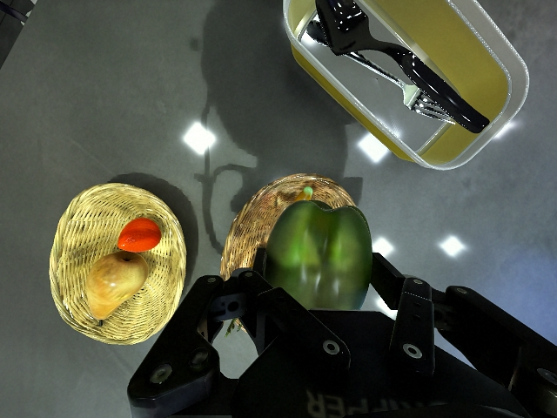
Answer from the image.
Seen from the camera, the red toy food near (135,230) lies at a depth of 0.256 meters.
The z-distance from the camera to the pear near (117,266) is 0.254 meters.
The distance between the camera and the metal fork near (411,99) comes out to 0.252 meters.
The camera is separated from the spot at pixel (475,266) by 0.311 meters.
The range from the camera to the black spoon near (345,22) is 0.231 meters.
